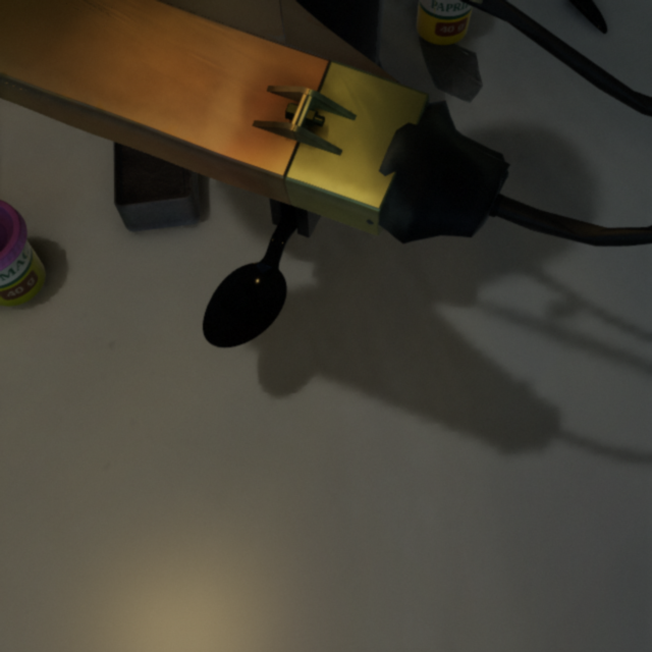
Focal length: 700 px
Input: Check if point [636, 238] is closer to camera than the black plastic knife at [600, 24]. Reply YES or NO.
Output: YES
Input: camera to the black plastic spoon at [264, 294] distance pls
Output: 369 mm
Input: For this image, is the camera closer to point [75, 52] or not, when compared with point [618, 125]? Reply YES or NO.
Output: YES
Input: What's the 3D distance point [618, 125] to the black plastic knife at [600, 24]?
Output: 98 mm
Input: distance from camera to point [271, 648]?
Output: 358 mm
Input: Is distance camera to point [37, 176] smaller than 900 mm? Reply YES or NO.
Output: YES
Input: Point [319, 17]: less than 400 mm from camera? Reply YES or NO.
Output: YES
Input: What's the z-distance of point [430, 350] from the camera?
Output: 429 mm
